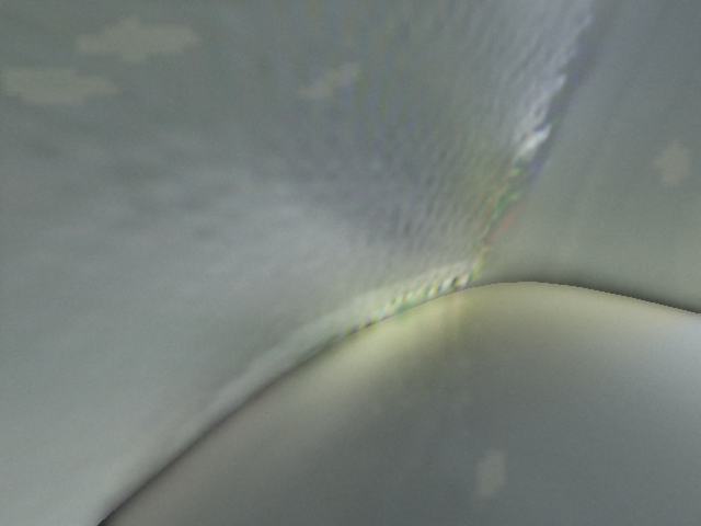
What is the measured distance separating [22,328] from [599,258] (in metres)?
0.181

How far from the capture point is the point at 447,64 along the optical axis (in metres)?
0.050

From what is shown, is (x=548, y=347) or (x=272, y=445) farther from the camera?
(x=548, y=347)

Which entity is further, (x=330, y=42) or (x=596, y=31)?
(x=596, y=31)

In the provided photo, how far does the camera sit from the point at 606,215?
0.333ft

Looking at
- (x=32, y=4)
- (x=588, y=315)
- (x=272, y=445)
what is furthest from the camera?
(x=588, y=315)

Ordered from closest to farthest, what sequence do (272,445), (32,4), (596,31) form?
1. (32,4)
2. (272,445)
3. (596,31)

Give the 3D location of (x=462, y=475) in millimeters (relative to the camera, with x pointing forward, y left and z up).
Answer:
(42, -22, -41)

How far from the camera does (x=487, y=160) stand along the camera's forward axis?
74mm

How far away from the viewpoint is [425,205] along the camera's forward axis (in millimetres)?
65

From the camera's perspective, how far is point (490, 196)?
83mm

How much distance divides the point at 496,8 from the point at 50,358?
0.103 metres

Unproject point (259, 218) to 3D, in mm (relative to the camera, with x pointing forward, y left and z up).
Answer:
(39, 17, 8)

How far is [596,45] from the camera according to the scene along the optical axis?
0.243 feet

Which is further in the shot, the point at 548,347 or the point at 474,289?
the point at 474,289

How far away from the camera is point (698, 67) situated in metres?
0.081

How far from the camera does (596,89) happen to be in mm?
81

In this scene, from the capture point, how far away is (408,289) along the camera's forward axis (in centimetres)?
7.9

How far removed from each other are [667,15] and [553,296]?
0.106 m

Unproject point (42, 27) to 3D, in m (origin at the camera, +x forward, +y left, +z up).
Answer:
(0.021, 0.029, 0.022)

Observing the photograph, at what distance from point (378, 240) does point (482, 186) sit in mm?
48

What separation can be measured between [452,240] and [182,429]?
0.090 meters

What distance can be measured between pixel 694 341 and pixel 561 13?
12.6cm
